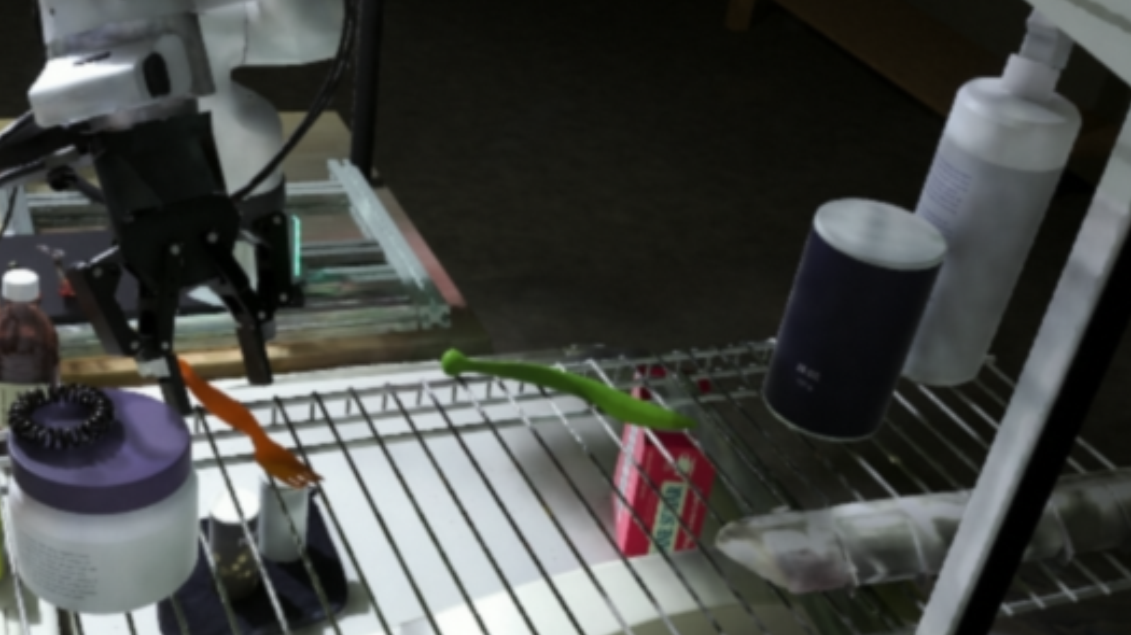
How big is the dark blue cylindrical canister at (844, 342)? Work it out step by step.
True span: about 15.8 cm
Endpoints: (813, 436), (890, 204)
Span in pixels = sqrt((890 - 813)^2 + (436 - 204)^2) = 244 px
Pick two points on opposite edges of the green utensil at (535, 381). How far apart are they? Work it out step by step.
True span: about 17.4 cm
Endpoints: (444, 357), (697, 424)
Span in pixels = sqrt((697 - 444)^2 + (424 - 357)^2) = 262 px
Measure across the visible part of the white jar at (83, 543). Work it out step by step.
True span: about 9.1 cm
Endpoints: (15, 549), (197, 534)
Span in pixels = sqrt((197 - 15)^2 + (549 - 534)^2) = 183 px
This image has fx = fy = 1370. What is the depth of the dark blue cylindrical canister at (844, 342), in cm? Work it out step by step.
Distance = focal length * true span / span in pixels = 1370 * 15.8 / 244 = 88.7 cm
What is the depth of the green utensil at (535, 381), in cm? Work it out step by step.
Distance = focal length * true span / span in pixels = 1370 * 17.4 / 262 = 91.0 cm
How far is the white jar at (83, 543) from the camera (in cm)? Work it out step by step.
Distance = focal length * true span / span in pixels = 1370 * 9.1 / 183 = 68.1 cm
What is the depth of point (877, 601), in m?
0.80
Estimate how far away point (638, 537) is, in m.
1.23
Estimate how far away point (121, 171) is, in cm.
77.3
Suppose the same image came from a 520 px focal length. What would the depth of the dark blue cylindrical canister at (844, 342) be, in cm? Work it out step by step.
Distance = focal length * true span / span in pixels = 520 * 15.8 / 244 = 33.7 cm
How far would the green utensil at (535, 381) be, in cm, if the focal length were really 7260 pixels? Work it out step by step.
Distance = focal length * true span / span in pixels = 7260 * 17.4 / 262 = 482.2 cm
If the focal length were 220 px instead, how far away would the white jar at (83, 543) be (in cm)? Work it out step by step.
Distance = focal length * true span / span in pixels = 220 * 9.1 / 183 = 10.9 cm
